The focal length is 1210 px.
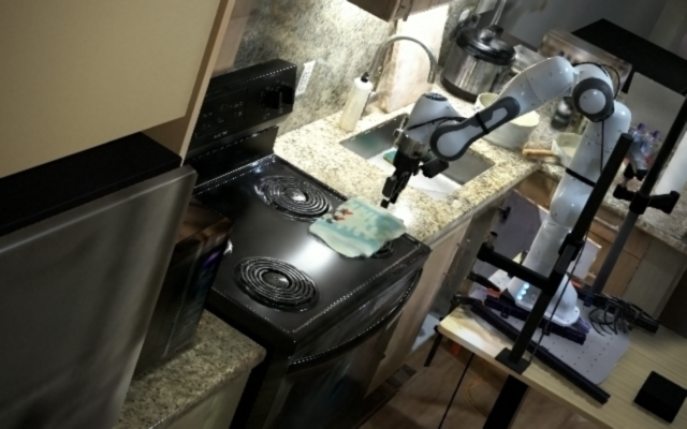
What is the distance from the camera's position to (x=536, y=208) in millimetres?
4363

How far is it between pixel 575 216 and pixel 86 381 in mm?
1799

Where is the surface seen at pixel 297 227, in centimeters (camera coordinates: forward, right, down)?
(327.3, -12.4, 3.6)

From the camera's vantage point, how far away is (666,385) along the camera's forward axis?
331.8 centimetres

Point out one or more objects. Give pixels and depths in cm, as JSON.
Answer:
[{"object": "white soap bottle", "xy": [360, 91], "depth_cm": 398.8}, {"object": "stove coil", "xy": [293, 203], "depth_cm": 335.5}, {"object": "small black box", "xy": [655, 386], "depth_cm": 329.4}, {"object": "steel pressure cooker", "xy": [474, 67], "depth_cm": 463.2}]

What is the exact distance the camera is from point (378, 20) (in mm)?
4058

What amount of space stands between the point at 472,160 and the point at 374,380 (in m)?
0.868

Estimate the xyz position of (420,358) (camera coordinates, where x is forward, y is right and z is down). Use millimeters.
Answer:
(4646, 296, 556)

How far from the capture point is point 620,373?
3399 mm

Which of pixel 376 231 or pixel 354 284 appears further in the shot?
pixel 376 231

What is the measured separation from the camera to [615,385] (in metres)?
3.335

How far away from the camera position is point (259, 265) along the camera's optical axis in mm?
3014

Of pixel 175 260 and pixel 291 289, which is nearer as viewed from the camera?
pixel 175 260

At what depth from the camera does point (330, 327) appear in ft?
9.692

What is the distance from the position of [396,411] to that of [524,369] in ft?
3.733

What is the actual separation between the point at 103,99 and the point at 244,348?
1.323m

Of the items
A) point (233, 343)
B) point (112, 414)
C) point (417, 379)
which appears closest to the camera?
point (112, 414)

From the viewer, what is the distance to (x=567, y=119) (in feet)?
15.419
